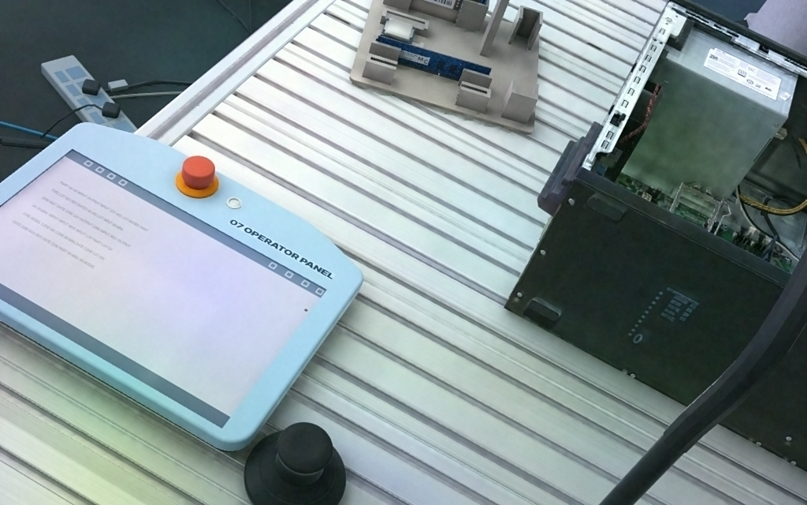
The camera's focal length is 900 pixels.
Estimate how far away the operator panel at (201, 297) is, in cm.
75.8
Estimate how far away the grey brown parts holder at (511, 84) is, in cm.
108.0
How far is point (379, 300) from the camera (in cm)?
81.5
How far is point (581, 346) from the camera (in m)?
0.831
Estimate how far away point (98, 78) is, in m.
2.077
